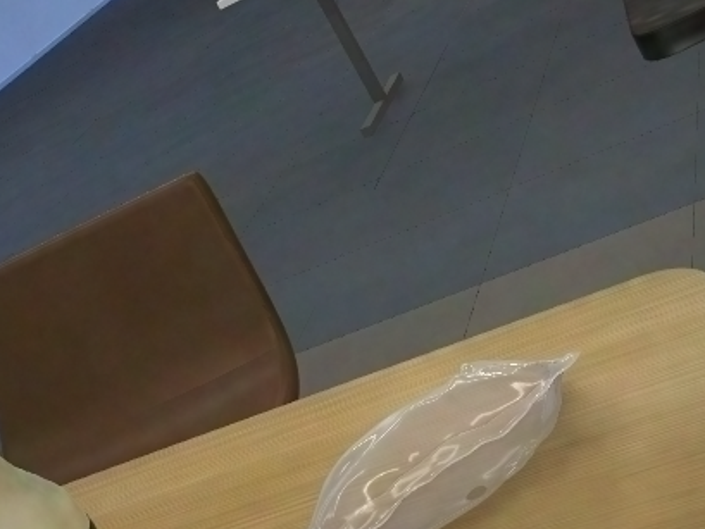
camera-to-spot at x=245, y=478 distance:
0.865 meters
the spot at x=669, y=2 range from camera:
0.825 meters
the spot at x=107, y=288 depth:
1.761 meters
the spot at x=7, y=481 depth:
0.527 meters
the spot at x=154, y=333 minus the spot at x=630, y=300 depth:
0.941 meters
